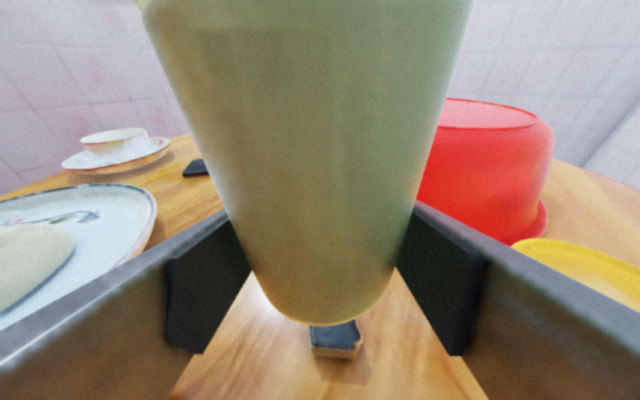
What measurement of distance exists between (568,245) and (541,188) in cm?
16.5

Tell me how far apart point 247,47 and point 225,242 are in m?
0.06

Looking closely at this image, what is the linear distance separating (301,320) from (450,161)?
0.23 m

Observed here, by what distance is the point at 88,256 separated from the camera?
231 millimetres

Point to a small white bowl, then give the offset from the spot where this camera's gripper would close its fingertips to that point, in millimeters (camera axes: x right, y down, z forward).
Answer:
[132, 144], offset (-434, -140, 344)

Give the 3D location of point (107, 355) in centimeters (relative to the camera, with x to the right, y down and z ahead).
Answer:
(-3.3, 2.5, 3.0)

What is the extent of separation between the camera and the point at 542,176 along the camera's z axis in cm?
23.0

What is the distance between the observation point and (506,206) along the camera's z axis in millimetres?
225

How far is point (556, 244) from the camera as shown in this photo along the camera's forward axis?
0.13 metres

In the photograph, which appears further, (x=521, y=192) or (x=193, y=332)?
(x=521, y=192)

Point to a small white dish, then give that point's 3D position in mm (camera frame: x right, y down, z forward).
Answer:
(74, 164), at (-563, -81, 435)

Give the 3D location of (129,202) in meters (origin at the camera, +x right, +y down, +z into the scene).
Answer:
(-0.313, 0.004, 0.311)

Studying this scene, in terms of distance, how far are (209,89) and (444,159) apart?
0.24 metres

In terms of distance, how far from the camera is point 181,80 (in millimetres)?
29

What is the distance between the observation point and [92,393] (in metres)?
0.03

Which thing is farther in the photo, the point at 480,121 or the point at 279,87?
the point at 480,121

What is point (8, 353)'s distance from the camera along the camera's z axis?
2.1 cm

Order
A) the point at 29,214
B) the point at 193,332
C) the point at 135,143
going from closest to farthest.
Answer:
the point at 193,332
the point at 29,214
the point at 135,143

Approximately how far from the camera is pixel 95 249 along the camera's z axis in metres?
0.24
